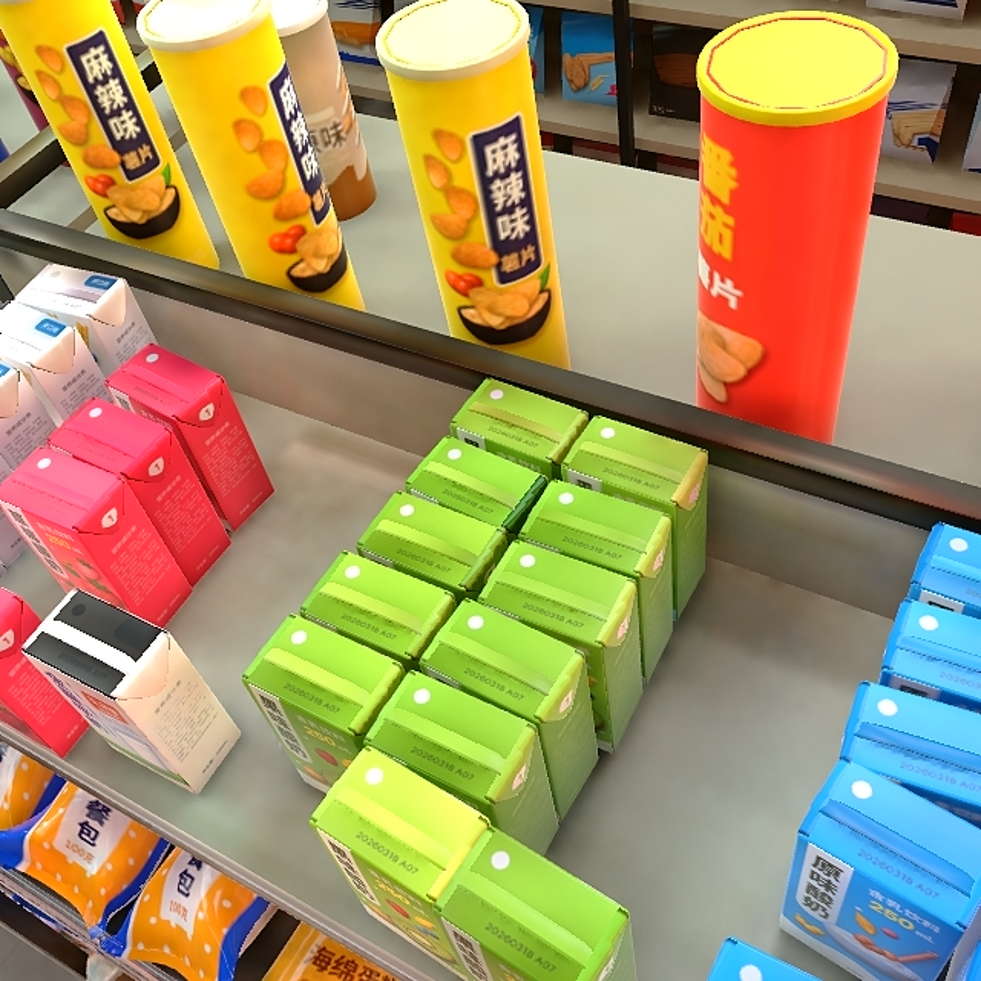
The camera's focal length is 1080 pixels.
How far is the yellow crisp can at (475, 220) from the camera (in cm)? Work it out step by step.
Physical span ≈ 6.9 cm
Opposite edges: (424, 231), (548, 206)
Apparent span = √((548 − 424)² + (231 − 206)²) = 126 px
Distance = focal length × physical span / apparent span = 1080 × 6.9 / 126 = 59.1 cm
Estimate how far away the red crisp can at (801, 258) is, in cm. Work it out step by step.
Physical span ≈ 7.7 cm
Opposite edges: (699, 242), (859, 268)
Apparent span = √((859 − 699)² + (268 − 242)²) = 162 px
Distance = focal length × physical span / apparent span = 1080 × 7.7 / 162 = 51.3 cm
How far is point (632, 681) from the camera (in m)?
0.535
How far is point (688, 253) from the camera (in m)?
0.749
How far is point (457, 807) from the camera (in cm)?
42.6
